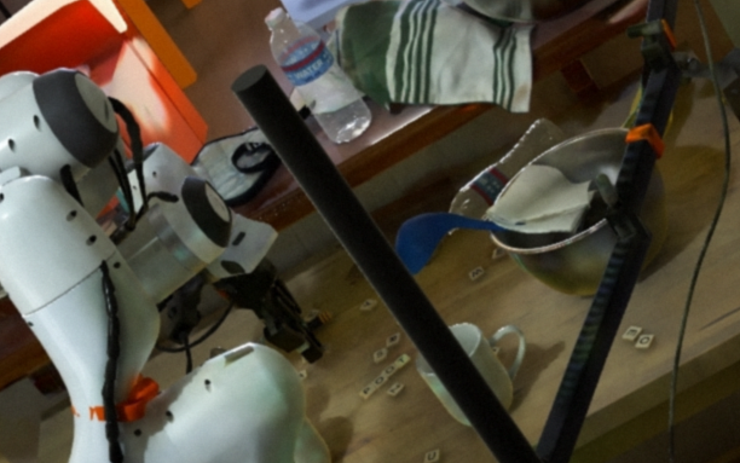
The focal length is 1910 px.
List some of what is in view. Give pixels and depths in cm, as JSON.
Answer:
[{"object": "water bottle", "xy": [287, 45], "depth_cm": 246.2}, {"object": "blue ladle", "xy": [418, 232], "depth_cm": 223.0}, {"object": "white paper towel", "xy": [551, 194], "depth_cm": 227.9}]

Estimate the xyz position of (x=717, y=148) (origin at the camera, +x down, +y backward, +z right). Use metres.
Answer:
(-0.103, -2.353, 0.429)

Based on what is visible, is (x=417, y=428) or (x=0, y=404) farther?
(x=0, y=404)

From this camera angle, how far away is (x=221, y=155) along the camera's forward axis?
266.8 cm

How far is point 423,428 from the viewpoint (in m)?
2.227

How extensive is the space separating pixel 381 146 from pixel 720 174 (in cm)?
45.0

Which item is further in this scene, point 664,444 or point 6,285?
point 664,444

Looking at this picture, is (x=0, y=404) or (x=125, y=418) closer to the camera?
(x=125, y=418)

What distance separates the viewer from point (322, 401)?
7.840 ft

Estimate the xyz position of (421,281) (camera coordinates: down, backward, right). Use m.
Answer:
(0.065, -2.487, 0.067)

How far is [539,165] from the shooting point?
232.2 cm

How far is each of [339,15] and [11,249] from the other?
93.2 cm

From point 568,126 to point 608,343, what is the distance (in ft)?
3.328

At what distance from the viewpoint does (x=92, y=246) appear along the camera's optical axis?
69.94 inches

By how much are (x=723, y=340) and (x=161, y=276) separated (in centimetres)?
64.2

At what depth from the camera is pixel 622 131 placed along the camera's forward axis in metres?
2.267

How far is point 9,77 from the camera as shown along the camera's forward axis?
6.367 ft

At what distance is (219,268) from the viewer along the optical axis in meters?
2.304
